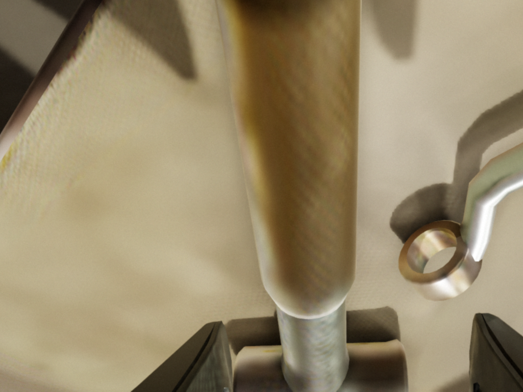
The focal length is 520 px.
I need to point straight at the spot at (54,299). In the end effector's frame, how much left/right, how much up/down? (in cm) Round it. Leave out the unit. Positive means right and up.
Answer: (-10, -4)
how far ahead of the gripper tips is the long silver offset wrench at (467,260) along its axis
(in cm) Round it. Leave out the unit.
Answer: 4
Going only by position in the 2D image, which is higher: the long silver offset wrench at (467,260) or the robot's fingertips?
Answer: the long silver offset wrench at (467,260)
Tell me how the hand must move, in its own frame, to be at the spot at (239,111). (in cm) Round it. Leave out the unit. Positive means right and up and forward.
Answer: (-2, 4, 3)
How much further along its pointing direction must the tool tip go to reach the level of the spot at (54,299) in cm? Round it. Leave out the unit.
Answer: 6
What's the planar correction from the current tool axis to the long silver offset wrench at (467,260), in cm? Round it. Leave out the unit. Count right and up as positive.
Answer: (3, -1)
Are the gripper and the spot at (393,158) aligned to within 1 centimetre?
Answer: no
